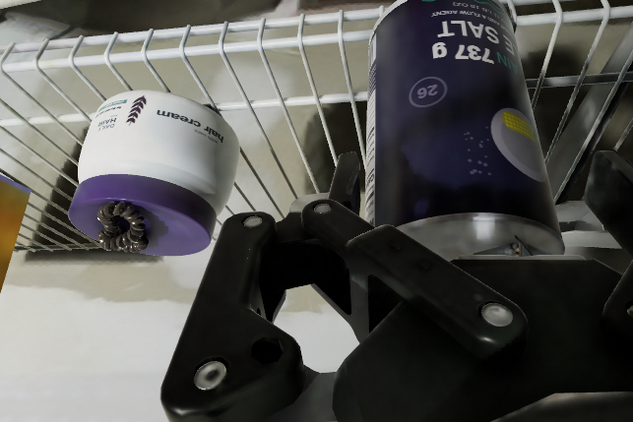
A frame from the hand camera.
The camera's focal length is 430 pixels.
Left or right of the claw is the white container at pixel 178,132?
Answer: left
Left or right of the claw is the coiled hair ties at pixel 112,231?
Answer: left
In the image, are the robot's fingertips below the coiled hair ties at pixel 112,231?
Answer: no
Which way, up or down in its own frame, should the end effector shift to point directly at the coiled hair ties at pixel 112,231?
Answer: down
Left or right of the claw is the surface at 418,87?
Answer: left
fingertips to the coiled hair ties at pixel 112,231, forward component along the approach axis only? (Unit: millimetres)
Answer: 61 millimetres
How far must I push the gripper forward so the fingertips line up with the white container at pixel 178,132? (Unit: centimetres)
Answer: 10 centimetres
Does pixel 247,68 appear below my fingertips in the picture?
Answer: no
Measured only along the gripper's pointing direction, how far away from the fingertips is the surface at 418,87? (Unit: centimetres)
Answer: 3 centimetres
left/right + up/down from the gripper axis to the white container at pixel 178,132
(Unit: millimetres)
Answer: left: 165 millimetres, down: 31 millimetres
